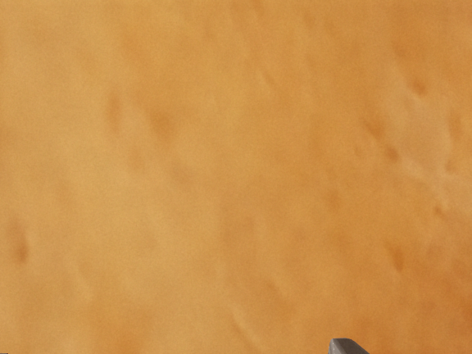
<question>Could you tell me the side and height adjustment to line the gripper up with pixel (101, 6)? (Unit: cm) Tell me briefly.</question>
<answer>Shift it 1.8 cm left and 1.7 cm up.</answer>
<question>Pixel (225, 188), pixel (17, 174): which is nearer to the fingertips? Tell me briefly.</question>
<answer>Pixel (17, 174), it's closer.</answer>
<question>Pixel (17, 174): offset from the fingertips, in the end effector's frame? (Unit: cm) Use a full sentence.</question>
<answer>Move the gripper 4.1 cm left, 2.2 cm down and 10.3 cm forward.</answer>
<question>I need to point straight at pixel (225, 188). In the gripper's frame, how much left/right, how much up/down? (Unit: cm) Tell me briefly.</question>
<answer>Move the gripper 2.1 cm right and 4.3 cm down.</answer>
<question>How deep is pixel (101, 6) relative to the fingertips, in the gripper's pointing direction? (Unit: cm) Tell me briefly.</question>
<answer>Roughly 13.6 cm ahead of the tips.</answer>
